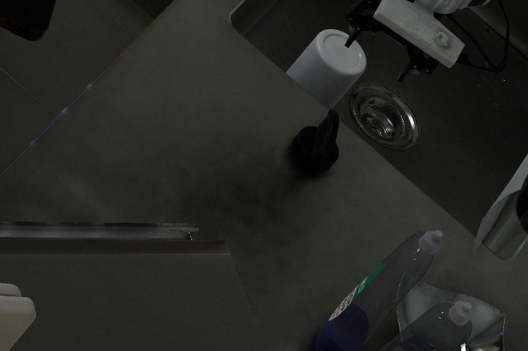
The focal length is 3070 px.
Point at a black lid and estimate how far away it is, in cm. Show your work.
Location: (314, 150)
Edge pixels: (301, 163), (338, 126)
Apparent size = √((338 - 301)² + (163 - 126)²) = 52 px
True size ≈ 7.8 cm
Distance = focal length · true size / apparent size = 3070 · 7.8 / 52 = 460.5 cm
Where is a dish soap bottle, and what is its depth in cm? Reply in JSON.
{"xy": [341, 334], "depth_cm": 417.6}
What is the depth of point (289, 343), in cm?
420.4
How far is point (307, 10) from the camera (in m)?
5.073
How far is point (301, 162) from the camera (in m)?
4.446
